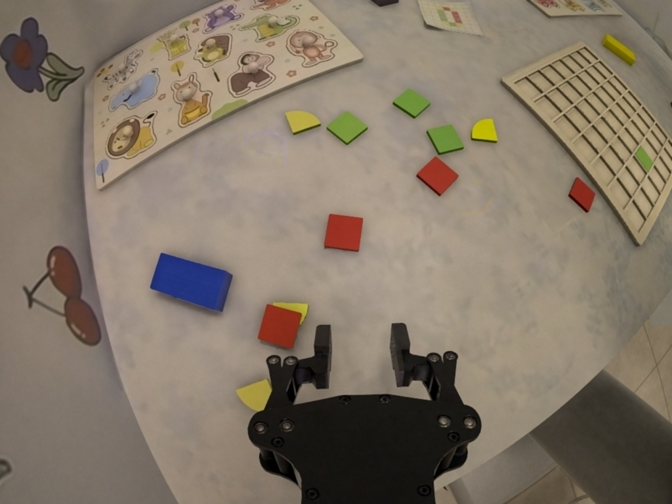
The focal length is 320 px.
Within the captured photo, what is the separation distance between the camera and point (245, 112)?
0.28 meters

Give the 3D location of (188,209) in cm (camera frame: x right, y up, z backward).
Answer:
(-12.5, 3.6, -25.4)

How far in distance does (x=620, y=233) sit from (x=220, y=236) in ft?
1.21

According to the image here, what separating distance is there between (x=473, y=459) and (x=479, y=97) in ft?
1.05

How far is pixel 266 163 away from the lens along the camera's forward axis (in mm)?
262

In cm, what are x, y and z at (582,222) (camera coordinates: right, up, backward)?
(22.4, 2.7, -23.5)

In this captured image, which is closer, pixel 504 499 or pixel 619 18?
pixel 619 18

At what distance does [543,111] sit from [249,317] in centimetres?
34.1

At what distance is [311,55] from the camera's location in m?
0.29

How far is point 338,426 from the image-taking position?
0.11m

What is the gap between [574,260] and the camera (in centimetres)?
22.7

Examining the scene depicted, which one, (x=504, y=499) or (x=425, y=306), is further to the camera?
(x=504, y=499)

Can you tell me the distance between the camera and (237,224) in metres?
0.25

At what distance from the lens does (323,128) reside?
0.27 meters

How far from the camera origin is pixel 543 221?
23.7 centimetres

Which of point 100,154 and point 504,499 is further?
point 504,499

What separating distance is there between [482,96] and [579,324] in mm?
231
